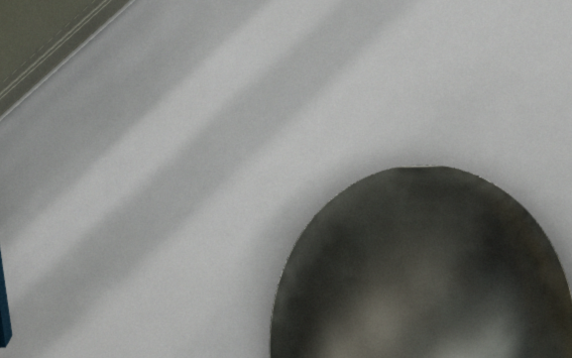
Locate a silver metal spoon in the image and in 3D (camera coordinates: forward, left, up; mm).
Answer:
(376, 357), at (141, -11, -23)

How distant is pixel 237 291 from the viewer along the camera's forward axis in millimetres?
150

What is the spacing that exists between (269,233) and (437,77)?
1.27 inches

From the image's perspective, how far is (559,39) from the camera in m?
0.155

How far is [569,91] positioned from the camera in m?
0.153

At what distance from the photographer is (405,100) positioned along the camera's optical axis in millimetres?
155

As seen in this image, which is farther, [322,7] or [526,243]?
[322,7]

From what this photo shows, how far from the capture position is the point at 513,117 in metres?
0.153

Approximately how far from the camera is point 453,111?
15.4 centimetres

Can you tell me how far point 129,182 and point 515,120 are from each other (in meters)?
0.054

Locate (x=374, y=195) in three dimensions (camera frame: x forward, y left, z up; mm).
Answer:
(133, -11, -2)

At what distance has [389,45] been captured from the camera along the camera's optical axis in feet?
0.515

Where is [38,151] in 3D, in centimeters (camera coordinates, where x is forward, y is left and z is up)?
(15.7, 3.5, 0.4)

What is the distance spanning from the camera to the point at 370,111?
15.5 cm

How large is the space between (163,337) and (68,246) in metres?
0.018

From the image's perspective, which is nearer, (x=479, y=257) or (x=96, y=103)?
(x=479, y=257)
